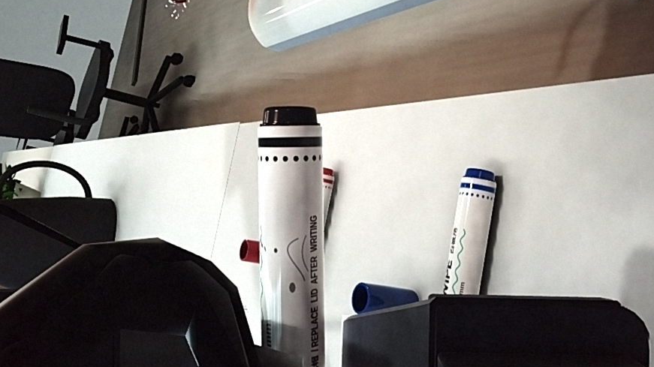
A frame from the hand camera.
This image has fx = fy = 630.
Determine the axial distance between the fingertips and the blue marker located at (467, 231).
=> About 11.7 cm
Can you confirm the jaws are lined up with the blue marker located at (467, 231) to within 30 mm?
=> No
